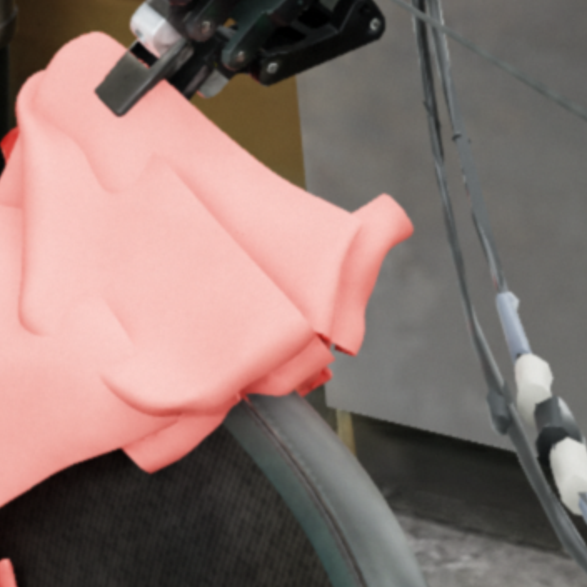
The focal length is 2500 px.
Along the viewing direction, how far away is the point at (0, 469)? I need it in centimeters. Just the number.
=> 88
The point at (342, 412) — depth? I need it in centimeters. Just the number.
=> 247
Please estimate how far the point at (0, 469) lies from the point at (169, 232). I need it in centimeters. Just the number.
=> 10
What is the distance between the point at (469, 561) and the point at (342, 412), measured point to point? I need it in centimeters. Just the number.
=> 22
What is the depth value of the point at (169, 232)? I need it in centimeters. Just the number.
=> 88
